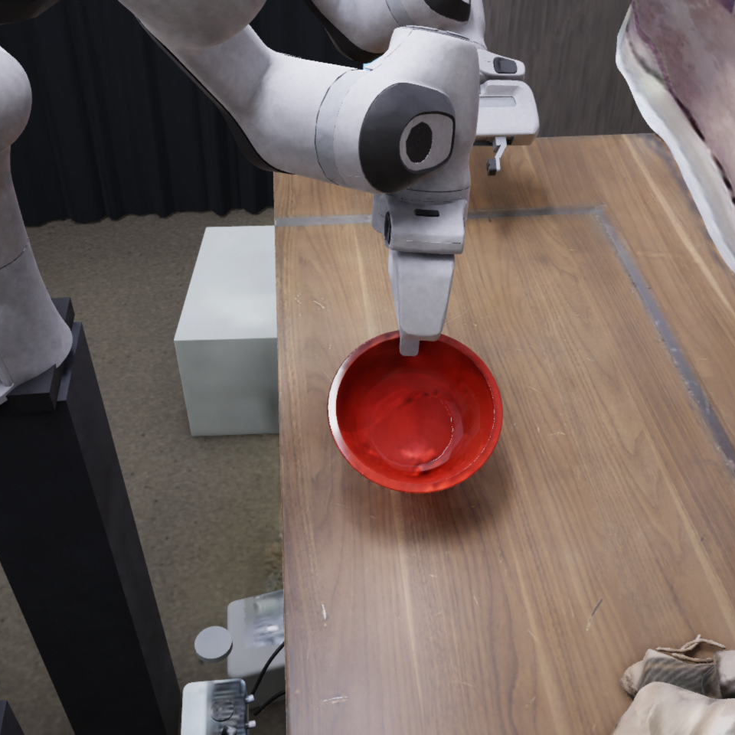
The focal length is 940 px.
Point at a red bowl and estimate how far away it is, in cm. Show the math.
Location: (419, 401)
Edge pixels: (326, 404), (502, 420)
Size in the image = √((502 - 326)² + (420 - 404)²) = 177 px
Real size ≈ 16.7 cm
Depth = focal length · real size / size in the image = 940 · 16.7 / 177 = 88.7 cm
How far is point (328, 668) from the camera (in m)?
0.797
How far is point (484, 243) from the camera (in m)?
1.278
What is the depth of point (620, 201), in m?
1.363
